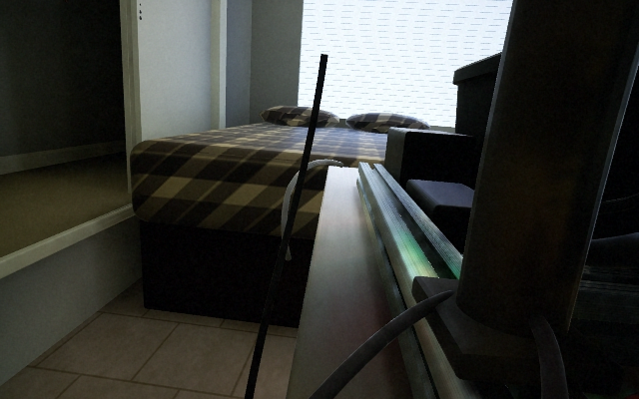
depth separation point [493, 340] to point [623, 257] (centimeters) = 10.9
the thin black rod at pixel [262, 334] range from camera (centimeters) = 27.2
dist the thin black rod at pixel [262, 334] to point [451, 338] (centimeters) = 19.8
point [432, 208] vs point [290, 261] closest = point [432, 208]
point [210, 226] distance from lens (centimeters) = 131.2
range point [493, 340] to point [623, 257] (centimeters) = 16.6
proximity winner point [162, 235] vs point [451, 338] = point [451, 338]
